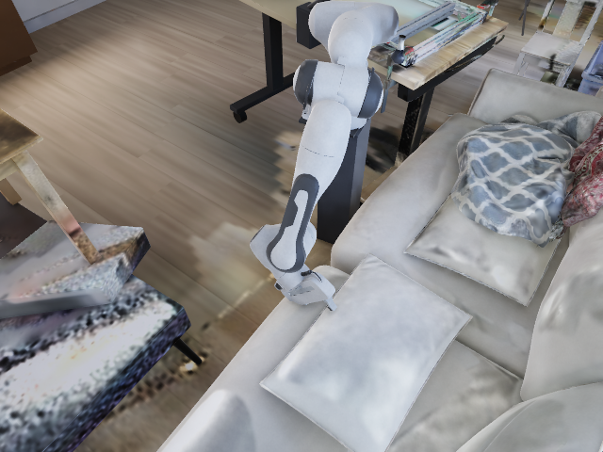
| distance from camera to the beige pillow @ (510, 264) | 1.274 meters |
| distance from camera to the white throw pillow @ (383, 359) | 1.084 meters |
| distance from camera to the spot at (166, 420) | 1.470 meters |
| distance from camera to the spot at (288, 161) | 2.304 meters |
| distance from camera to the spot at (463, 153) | 1.539 meters |
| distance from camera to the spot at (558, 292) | 1.068 meters |
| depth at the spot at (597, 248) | 1.033 meters |
